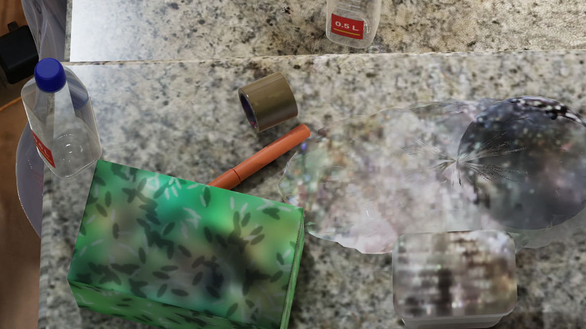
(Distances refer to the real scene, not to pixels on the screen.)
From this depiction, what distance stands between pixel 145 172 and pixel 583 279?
18.82 inches

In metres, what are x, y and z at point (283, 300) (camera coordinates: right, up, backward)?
(-0.010, -0.137, -1.710)

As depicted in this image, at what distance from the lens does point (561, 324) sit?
5.877 feet

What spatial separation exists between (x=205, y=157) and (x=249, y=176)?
5.5cm

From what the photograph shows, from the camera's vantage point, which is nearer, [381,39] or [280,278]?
[280,278]

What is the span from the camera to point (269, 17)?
2.11 meters

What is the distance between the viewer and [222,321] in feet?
5.63

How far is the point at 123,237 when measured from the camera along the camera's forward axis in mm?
1746

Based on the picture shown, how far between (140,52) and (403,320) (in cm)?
52.4

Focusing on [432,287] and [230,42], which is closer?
[432,287]

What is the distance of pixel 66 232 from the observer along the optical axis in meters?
1.85

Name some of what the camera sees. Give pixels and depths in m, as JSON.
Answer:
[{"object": "container", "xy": [423, 266], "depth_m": 1.761}, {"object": "green box", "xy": [122, 263], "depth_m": 1.733}, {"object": "bottle", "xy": [343, 17], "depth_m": 2.030}, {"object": "plastic wrap", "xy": [491, 177], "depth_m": 1.827}]

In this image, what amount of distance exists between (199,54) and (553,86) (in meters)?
0.44

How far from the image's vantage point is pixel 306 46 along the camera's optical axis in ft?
6.86

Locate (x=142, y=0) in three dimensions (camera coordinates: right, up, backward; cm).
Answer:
(-18.8, 20.5, -212.4)

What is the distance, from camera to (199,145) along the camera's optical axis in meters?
1.90

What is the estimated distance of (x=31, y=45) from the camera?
2.98 metres
